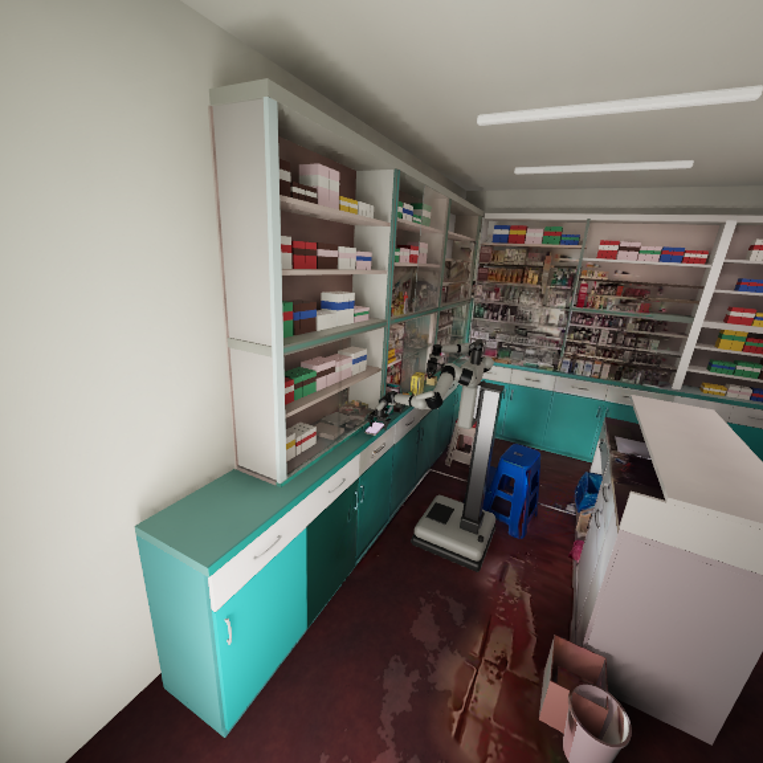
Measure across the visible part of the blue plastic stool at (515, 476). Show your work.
True size: about 60.9 cm
Edge pixels: (507, 524), (521, 445)
Size in pixels = sqrt((521 - 507)^2 + (524 - 445)^2) = 80 px
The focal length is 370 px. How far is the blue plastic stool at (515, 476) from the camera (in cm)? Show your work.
Depth = focal length * true size / size in pixels = 370 * 60.9 / 80 = 281.7 cm
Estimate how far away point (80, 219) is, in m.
1.127
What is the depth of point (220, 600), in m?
1.327
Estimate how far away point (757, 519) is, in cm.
134.8
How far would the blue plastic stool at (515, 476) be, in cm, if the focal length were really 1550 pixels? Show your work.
Depth = focal length * true size / size in pixels = 1550 * 60.9 / 80 = 1179.9 cm
